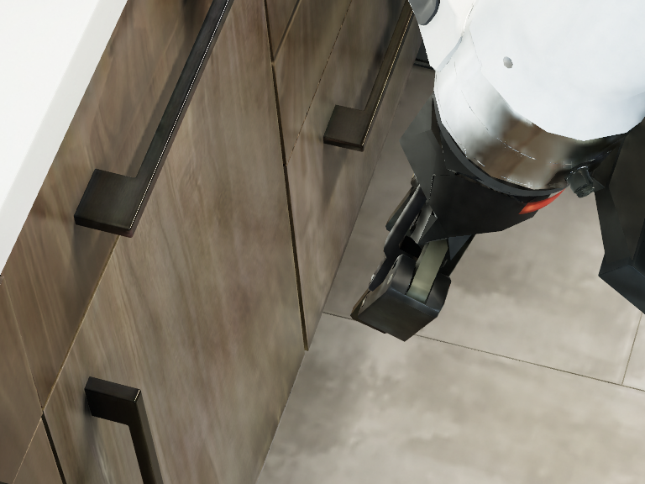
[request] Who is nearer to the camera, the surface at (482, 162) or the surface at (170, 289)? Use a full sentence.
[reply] Between the surface at (482, 162) and the surface at (170, 289), the one that comes first in depth is the surface at (482, 162).
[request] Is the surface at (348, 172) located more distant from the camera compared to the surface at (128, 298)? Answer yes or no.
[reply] yes
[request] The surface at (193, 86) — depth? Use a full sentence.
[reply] The image puts the surface at (193, 86) at a depth of 1.32 metres.
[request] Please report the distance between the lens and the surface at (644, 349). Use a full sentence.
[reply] The camera is separated from the surface at (644, 349) by 2.07 metres.
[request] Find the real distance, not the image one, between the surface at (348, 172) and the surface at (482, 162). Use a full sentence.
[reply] The surface at (348, 172) and the surface at (482, 162) are 0.99 metres apart.
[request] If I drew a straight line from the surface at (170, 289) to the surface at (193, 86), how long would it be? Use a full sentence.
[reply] From the surface at (170, 289) to the surface at (193, 86) it is 0.22 metres.
